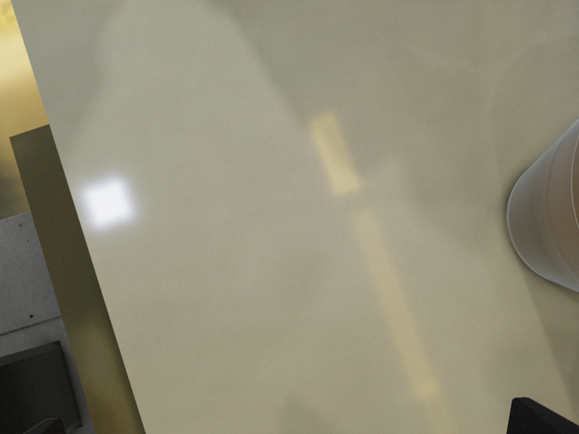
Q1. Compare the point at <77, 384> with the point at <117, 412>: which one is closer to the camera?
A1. point at <117, 412>

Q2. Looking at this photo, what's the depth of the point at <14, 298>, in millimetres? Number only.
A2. 766

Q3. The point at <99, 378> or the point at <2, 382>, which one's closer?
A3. point at <99, 378>

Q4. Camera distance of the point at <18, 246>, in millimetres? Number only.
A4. 775

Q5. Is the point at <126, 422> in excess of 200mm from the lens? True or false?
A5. True

